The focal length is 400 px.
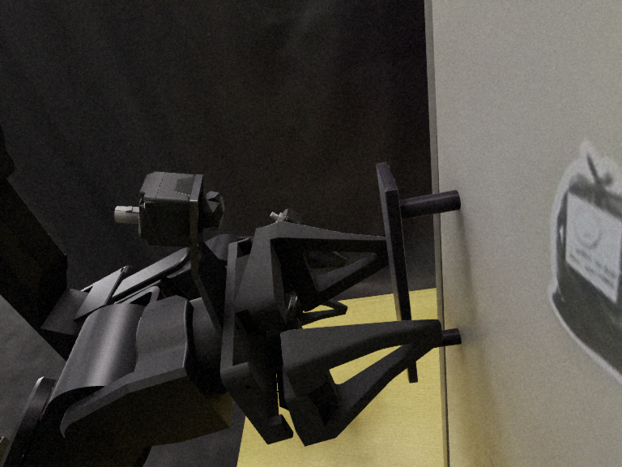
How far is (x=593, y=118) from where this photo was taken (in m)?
0.077

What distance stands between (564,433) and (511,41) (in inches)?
4.37

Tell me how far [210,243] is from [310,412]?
1.396 ft

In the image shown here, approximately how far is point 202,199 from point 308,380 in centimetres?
9.2

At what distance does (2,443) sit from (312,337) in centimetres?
66.1

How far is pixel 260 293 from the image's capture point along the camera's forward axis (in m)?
0.204

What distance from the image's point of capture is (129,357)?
215 millimetres

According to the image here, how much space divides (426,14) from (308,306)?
0.185 meters

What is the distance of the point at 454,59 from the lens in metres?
0.154

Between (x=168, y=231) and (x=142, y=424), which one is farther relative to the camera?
(x=142, y=424)

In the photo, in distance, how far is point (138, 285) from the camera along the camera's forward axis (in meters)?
0.586

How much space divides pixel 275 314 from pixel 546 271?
128 millimetres

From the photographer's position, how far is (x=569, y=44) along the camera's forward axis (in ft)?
0.264

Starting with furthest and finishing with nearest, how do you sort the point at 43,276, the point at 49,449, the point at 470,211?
the point at 43,276, the point at 49,449, the point at 470,211

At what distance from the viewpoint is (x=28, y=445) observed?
258 millimetres

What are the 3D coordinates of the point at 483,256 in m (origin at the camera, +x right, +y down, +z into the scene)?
(0.070, 0.009, 0.163)

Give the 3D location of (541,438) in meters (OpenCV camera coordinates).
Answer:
(0.078, 0.069, 0.135)

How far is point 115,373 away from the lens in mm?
205

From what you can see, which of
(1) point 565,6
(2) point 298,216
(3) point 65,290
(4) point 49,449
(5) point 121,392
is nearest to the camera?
(1) point 565,6

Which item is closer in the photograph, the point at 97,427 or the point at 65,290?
the point at 97,427

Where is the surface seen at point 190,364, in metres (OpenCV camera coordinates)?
(-0.058, 0.064, 0.194)

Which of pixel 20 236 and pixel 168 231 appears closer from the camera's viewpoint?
pixel 168 231

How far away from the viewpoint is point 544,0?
0.284 ft
